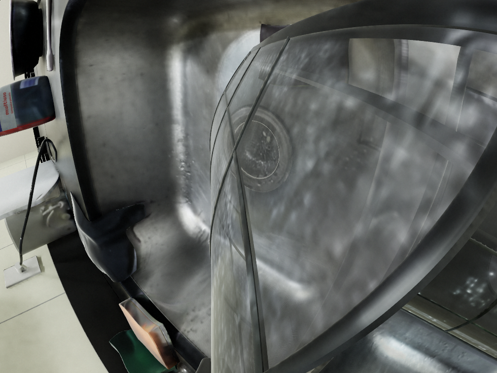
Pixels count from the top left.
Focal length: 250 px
- To get the tool pointing straight at the spray bottle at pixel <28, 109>, which way do I go and by how much, in centimeters? Positive means left and down.
= 30.0, -16.7
- For alignment with the dark cloth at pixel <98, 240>, is a rightward move of the end effector required? True or false?
= False.
- Which way to the orange sponge at pixel <155, 341> from the tool tip, left or right?
= left
